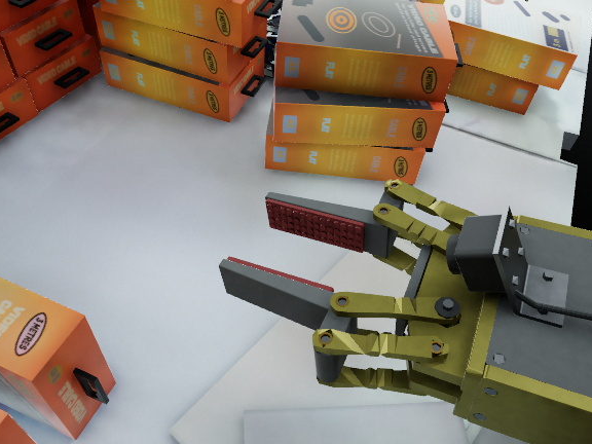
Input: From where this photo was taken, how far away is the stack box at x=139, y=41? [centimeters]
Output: 57
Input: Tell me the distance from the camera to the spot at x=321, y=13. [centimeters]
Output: 49
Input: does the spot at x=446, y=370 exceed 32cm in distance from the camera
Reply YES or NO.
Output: NO
